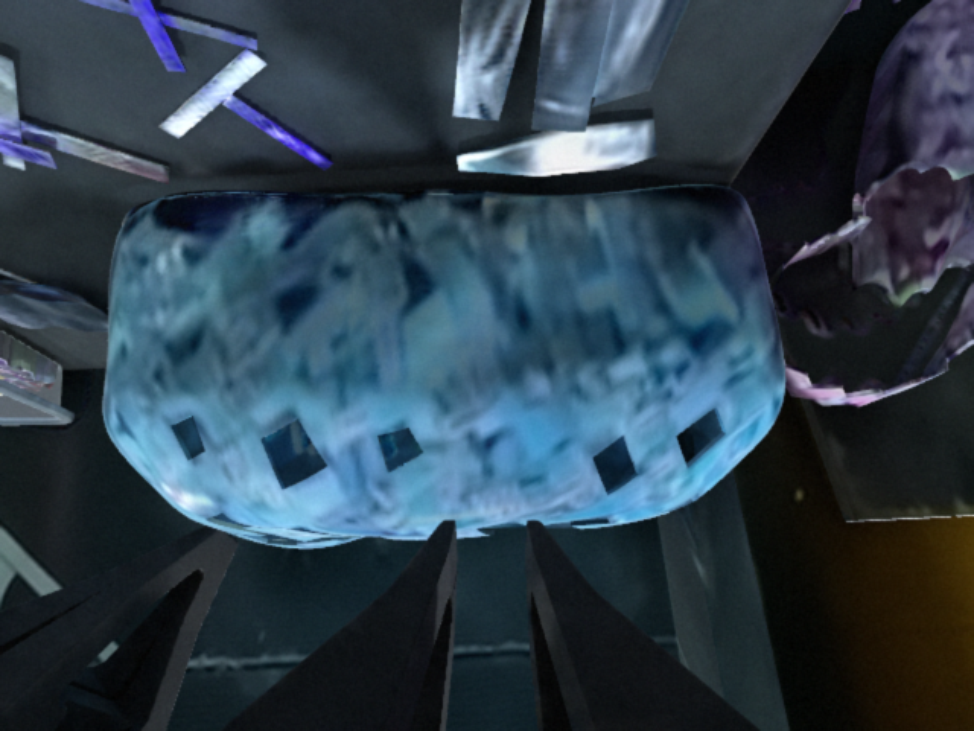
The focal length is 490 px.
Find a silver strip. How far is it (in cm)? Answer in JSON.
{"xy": [501, 34], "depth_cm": 11.6}
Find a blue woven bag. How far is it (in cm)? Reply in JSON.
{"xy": [580, 410], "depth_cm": 13.9}
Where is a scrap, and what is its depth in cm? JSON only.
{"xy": [26, 130], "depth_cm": 13.5}
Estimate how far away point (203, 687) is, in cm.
24.4
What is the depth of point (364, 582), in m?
0.261
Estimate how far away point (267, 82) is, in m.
0.128
